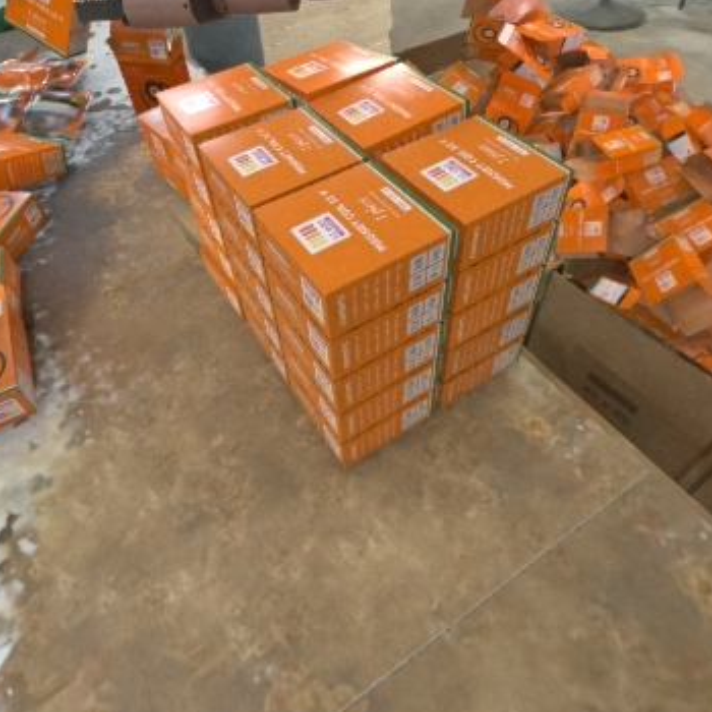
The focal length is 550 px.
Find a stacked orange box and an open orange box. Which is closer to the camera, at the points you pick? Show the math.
Stacked orange box: pixel (336, 226), depth ~ 38.8 cm
Open orange box: pixel (1, 267), depth ~ 68.7 cm
Compare the depths: 38.8 < 68.7
Closer to the camera: stacked orange box
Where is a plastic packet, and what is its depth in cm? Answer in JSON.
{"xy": [47, 110], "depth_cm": 97.0}
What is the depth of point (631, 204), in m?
1.220
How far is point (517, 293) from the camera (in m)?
0.491
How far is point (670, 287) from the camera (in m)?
1.059
